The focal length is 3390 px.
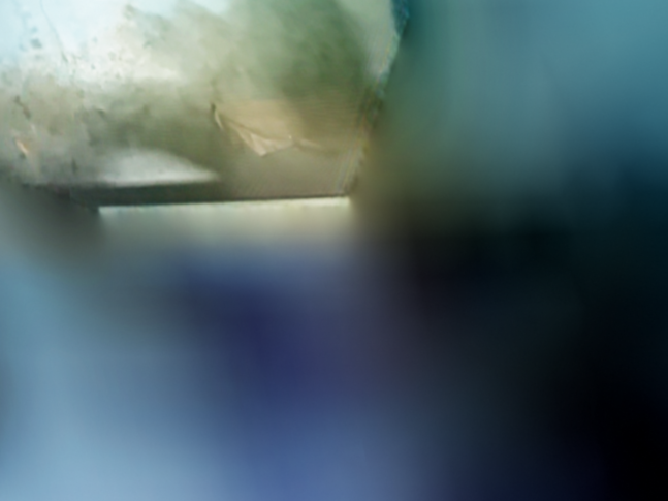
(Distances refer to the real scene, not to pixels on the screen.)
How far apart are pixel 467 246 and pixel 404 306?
0.302 feet

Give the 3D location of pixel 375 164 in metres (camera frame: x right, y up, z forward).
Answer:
(0.038, 0.080, 3.150)

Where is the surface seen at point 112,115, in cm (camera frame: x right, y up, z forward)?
(-20.9, 12.7, 319.8)

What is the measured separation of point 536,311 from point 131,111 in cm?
42.4

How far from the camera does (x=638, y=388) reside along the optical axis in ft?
10.436

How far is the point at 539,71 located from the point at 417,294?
0.264 m

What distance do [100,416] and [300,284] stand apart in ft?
0.877

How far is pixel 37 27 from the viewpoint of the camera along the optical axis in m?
3.179

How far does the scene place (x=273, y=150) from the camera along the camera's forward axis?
3171mm

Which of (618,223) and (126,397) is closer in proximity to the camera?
(618,223)

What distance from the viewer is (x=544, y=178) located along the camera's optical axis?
10.210ft

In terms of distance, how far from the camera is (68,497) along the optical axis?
339.6cm

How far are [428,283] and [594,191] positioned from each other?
191 mm

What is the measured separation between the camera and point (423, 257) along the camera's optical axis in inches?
125.16

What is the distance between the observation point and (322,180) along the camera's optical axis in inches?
124.85

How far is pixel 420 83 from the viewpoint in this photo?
310.3 cm

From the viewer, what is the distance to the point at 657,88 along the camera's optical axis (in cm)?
304.6

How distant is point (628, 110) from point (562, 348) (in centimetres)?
25.6

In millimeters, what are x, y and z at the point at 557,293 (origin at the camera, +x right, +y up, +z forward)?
(208, -40, 3160)
